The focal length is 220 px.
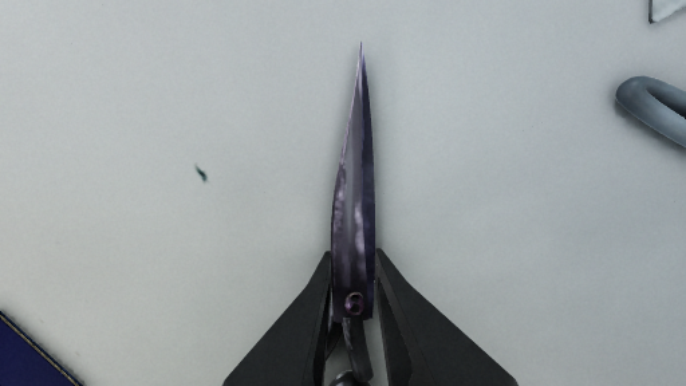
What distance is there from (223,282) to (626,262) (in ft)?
0.790

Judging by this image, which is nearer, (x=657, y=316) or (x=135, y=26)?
(x=135, y=26)

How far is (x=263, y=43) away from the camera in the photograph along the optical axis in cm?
11.4

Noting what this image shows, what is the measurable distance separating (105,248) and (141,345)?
0.213ft

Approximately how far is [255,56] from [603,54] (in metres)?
0.182

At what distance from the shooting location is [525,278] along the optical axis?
0.131 metres

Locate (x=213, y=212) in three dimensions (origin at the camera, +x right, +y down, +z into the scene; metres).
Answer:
(-0.074, 0.011, 0.126)

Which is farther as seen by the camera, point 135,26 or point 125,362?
point 125,362

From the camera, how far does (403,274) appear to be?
0.430 ft

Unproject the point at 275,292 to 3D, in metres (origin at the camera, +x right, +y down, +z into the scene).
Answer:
(-0.041, 0.061, 0.133)

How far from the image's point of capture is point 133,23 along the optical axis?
112 millimetres

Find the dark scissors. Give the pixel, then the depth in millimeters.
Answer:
[359, 241], 119 millimeters

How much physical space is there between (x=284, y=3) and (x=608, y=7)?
0.540 feet

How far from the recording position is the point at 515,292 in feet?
0.436

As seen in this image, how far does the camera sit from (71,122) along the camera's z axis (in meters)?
0.119

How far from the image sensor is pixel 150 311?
0.441ft

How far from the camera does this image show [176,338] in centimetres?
13.7
